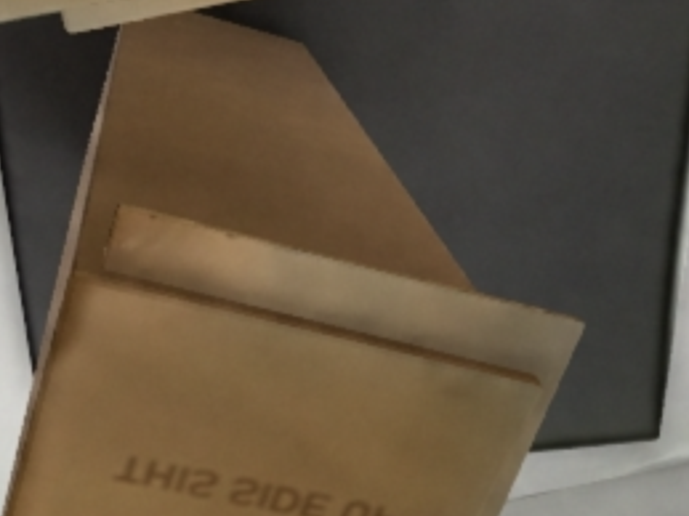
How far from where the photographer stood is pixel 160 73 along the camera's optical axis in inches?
8.12

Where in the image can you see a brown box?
[323, 466]

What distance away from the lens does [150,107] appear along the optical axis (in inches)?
6.98

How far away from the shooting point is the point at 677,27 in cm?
33.7

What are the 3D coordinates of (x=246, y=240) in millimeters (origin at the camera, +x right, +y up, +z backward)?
(-12, 2, -110)

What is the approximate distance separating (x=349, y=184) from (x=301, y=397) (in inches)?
2.63

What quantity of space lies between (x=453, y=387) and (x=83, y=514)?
0.167 ft

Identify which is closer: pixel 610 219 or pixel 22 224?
pixel 22 224

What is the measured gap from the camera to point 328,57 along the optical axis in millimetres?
316

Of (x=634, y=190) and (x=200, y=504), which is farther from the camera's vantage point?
(x=634, y=190)

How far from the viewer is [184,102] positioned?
7.47 inches

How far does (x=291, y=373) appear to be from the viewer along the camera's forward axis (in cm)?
11.5

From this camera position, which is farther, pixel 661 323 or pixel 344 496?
pixel 661 323

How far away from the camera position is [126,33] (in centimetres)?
23.4

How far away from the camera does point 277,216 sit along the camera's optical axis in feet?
0.478

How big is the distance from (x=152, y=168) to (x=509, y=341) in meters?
0.062

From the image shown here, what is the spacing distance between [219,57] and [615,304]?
0.683 ft

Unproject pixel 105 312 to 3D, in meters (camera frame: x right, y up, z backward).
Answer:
(-0.029, -0.007, -0.107)
